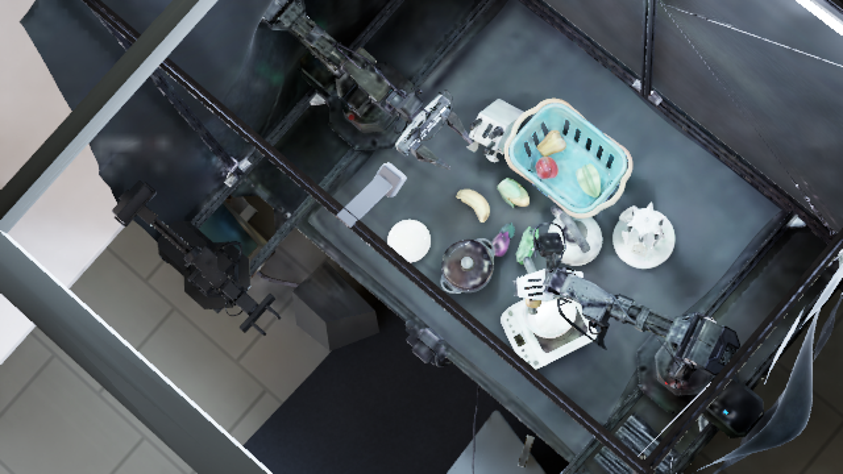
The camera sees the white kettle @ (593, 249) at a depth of 4.01 m.
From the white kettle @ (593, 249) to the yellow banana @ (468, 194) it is 0.31 m.
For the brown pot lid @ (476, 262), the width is 0.12 m.
